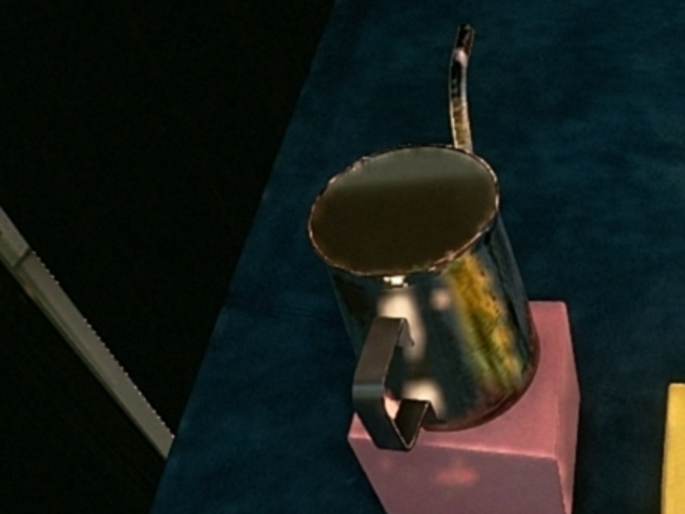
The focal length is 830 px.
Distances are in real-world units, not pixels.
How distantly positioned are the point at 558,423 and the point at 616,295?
135 millimetres

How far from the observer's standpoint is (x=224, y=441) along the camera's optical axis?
0.406 meters

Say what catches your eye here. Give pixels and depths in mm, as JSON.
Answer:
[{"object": "pink block", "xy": [528, 490], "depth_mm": 298}, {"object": "silver metal pouring kettle", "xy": [427, 264], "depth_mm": 245}]

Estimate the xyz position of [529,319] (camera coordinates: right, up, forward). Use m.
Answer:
(0.067, -0.023, 0.293)

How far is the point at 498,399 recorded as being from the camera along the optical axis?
288mm

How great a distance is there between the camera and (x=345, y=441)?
0.386 m

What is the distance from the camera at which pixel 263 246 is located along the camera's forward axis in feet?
1.651

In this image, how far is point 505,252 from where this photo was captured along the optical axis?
0.881 ft

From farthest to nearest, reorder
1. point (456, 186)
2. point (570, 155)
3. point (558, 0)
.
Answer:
point (558, 0)
point (570, 155)
point (456, 186)

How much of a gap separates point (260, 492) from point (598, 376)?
164 millimetres

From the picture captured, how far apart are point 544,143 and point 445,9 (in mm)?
195

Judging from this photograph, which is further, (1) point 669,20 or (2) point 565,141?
(1) point 669,20

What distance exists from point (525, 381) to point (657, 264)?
0.153 metres

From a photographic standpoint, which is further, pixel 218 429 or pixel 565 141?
pixel 565 141

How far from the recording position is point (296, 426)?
0.400m

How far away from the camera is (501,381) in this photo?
0.932 feet

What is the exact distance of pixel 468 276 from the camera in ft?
0.832

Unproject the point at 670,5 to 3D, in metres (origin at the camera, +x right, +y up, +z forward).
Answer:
(0.227, 0.174, 0.569)
